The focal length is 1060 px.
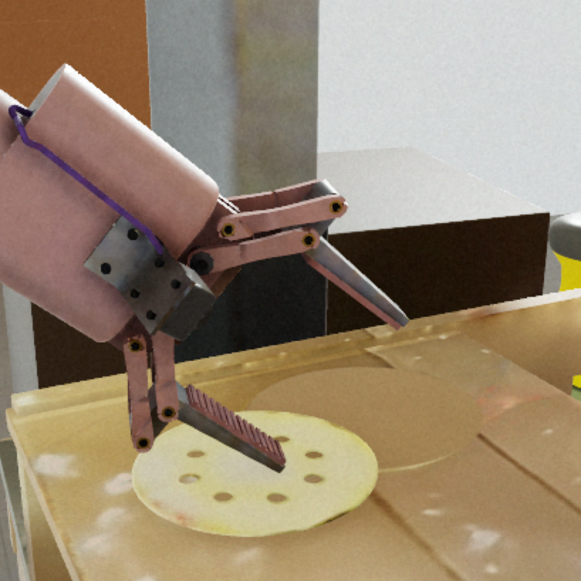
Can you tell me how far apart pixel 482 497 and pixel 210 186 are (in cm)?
18.9

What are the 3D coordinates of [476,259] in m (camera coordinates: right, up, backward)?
(0.293, 0.049, -1.663)

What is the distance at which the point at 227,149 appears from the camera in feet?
3.16

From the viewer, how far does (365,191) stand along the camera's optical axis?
5.887 feet

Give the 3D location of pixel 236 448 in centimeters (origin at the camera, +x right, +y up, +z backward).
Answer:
(-2.5, -7.3, -49.0)

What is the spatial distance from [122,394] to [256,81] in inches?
17.45

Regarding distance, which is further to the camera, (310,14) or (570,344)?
(310,14)

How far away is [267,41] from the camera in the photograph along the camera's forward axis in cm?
95.6

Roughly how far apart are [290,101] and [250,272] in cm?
16.3

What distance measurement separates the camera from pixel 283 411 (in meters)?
0.57

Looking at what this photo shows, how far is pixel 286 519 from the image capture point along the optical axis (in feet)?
1.52

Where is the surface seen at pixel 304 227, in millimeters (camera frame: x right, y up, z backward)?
(6, 27, -459)

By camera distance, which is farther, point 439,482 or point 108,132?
point 439,482

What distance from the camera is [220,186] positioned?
980 mm

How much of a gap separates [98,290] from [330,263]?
0.10 meters

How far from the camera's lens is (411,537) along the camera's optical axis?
0.46 metres

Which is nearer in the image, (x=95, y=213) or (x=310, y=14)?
(x=95, y=213)

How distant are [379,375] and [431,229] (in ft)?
3.36

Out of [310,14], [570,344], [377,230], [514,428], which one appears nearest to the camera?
[514,428]

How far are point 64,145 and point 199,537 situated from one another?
0.17 m

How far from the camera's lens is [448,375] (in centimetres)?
61.4

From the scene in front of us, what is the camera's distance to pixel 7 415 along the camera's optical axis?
1.888 ft

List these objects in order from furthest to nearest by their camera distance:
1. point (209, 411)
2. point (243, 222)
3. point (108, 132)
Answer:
point (209, 411) → point (243, 222) → point (108, 132)
